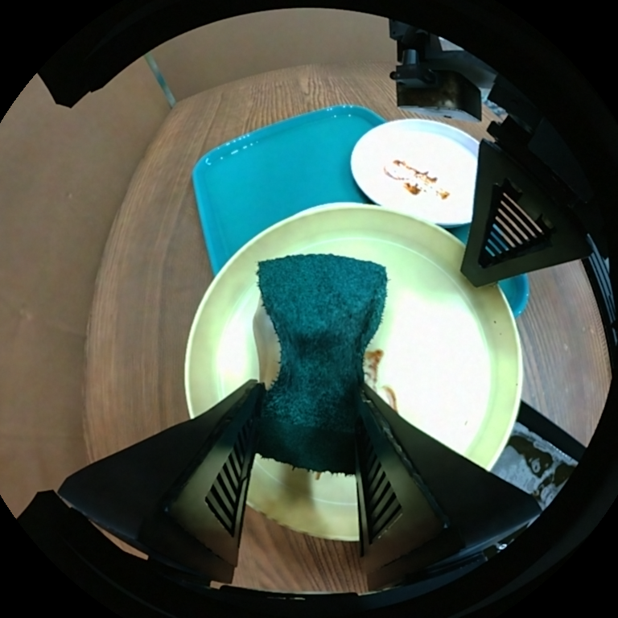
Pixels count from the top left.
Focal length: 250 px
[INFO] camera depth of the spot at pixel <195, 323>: 12.4 cm
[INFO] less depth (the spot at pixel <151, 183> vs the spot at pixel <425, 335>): The spot at pixel <425, 335>
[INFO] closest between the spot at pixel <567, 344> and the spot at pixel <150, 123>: The spot at pixel <567, 344>
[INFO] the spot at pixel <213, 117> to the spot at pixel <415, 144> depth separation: 13.7 cm
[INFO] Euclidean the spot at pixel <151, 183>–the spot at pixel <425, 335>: 47.9 cm
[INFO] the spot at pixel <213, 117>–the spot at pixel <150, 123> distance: 19.2 cm
